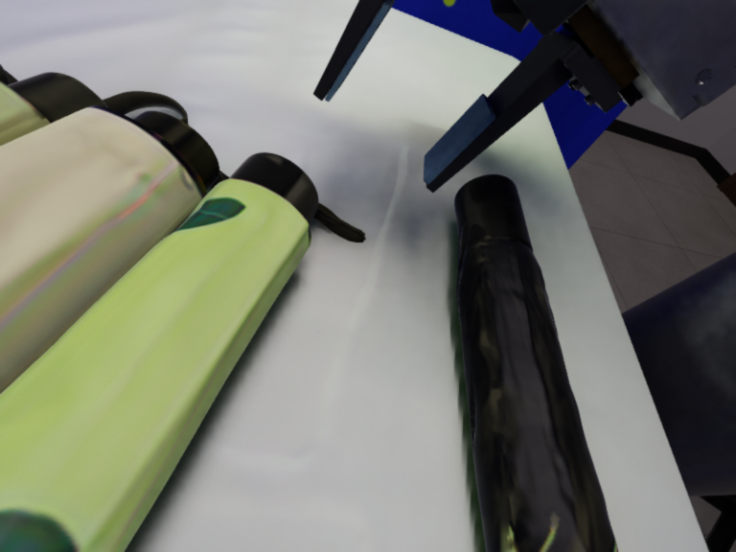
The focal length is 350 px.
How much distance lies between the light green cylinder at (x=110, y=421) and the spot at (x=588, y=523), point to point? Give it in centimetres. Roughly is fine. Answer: 15
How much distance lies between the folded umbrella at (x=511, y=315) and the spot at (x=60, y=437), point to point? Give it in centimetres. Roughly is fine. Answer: 16
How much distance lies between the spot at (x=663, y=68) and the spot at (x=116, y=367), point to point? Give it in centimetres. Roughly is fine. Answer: 19
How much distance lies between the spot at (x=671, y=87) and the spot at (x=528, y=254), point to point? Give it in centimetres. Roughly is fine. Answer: 9
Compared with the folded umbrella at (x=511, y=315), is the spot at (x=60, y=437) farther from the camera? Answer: no
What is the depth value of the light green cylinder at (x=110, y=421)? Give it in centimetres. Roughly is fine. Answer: 9
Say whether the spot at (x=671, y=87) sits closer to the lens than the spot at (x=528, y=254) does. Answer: yes
